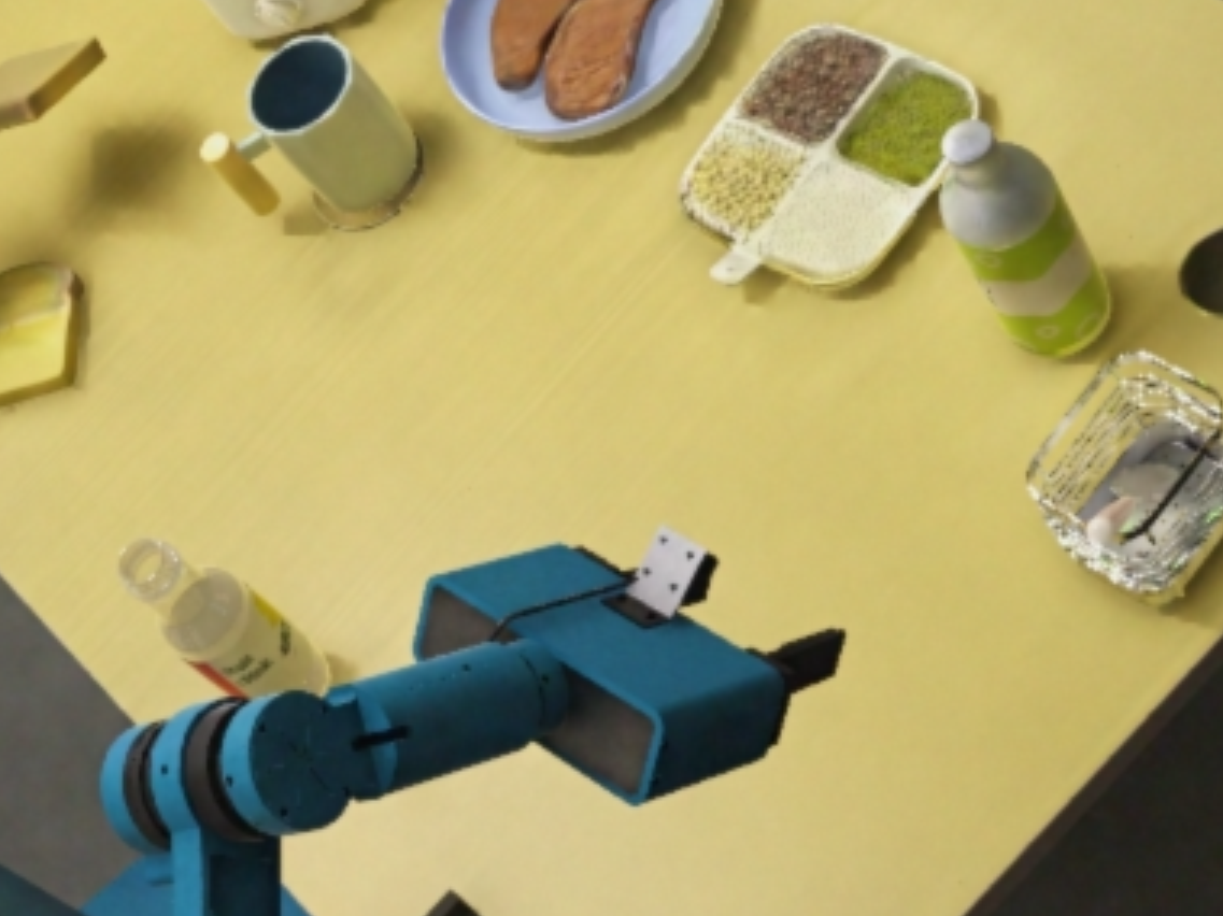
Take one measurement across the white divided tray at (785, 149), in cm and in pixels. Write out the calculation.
True size ≈ 19.5 cm
Edges: (731, 286), (906, 48)
Size in pixels = √((906 − 731)² + (286 − 48)²) = 295 px
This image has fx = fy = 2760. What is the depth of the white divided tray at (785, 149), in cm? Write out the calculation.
Depth = focal length × true size / size in pixels = 2760 × 19.5 / 295 = 182.4 cm
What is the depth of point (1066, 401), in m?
1.63
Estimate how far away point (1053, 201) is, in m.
1.53
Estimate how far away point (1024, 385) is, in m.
1.64
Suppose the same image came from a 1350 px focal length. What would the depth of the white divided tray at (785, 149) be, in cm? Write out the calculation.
Depth = focal length × true size / size in pixels = 1350 × 19.5 / 295 = 89.2 cm
